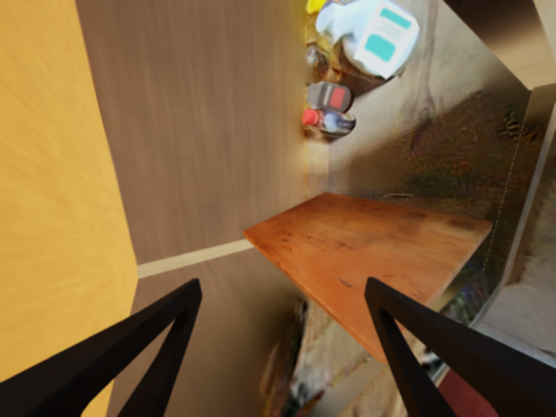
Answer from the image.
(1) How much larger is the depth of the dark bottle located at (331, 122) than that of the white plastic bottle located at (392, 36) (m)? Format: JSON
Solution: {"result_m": 0.161}
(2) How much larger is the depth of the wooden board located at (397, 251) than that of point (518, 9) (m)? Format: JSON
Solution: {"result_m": 0.184}
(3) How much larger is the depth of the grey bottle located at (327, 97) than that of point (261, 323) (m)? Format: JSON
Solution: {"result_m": 0.212}
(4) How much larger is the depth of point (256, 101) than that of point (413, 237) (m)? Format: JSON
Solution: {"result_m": 0.144}
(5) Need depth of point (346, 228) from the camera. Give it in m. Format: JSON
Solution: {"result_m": 0.408}
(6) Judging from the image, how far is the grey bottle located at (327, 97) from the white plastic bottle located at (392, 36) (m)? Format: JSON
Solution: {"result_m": 0.169}
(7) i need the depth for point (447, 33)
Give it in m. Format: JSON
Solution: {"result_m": 0.342}
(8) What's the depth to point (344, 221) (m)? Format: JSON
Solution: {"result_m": 0.441}
